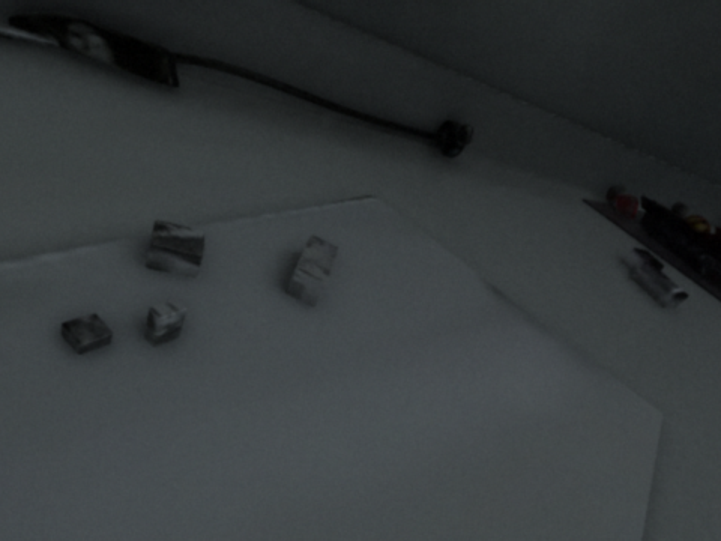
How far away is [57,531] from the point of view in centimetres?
14.3

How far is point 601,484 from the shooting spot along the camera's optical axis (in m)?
0.264

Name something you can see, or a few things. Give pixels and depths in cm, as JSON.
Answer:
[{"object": "small grey block", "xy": [164, 317], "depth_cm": 19.8}, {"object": "low dark grey block", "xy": [86, 326], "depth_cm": 19.2}, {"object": "dark bulky toy", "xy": [706, 250], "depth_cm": 75.4}, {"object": "long grey block", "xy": [308, 286], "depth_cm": 26.5}, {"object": "small grey cylinder", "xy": [663, 289], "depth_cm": 56.4}]

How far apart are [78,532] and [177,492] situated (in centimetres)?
3.1

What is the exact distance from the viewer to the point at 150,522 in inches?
6.12

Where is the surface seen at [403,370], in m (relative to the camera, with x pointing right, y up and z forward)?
(0.025, -0.058, 0.265)

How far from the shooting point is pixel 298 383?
22.6 cm

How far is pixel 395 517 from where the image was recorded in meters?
0.194

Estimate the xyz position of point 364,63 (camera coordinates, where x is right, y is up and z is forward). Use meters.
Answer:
(0.005, 0.243, 0.536)

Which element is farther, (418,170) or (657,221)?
(657,221)

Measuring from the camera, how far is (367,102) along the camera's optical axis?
57.3cm

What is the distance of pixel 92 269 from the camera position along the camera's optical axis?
0.224 metres

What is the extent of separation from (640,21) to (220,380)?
2.531ft

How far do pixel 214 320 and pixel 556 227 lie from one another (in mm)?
530

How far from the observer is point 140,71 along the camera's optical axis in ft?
1.355

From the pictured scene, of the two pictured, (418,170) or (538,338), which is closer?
(538,338)

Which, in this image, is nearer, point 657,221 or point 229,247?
point 229,247

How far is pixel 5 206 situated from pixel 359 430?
0.716 ft
